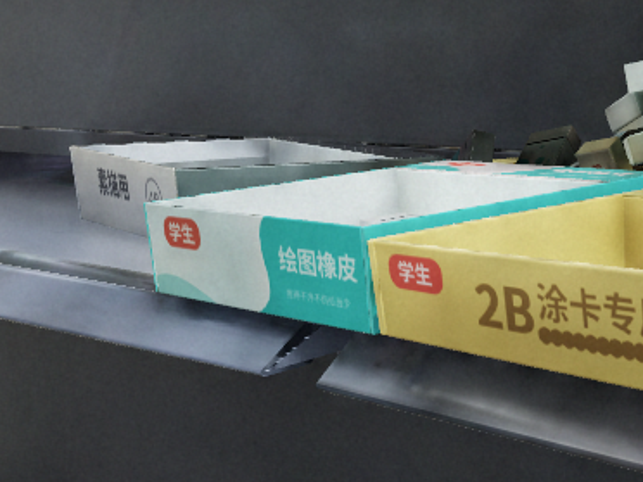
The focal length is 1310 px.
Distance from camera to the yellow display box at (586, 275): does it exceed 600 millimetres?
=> No
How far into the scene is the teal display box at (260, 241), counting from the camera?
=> Approx. 438 millimetres
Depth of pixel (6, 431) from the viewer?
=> Approx. 1238 millimetres
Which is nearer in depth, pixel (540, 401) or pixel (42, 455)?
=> Pixel (540, 401)
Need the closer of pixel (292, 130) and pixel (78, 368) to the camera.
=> Pixel (292, 130)
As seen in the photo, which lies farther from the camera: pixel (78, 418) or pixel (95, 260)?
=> Pixel (78, 418)
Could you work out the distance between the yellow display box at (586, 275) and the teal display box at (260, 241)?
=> Approx. 135 millimetres
